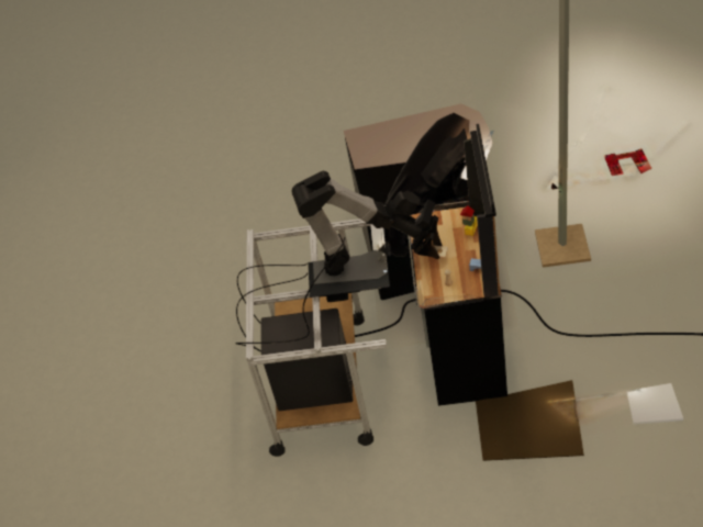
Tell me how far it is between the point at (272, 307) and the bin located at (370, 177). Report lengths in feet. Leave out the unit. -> 1.9
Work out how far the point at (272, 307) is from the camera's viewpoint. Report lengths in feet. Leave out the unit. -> 13.7
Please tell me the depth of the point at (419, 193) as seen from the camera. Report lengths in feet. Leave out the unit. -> 13.0
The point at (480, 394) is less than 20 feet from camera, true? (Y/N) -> Y
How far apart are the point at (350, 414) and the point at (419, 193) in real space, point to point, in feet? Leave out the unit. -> 2.5
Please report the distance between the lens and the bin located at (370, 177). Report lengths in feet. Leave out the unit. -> 13.4
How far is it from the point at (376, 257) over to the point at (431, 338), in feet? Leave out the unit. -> 1.0
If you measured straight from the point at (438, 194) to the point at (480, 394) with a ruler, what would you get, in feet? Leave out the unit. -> 2.3
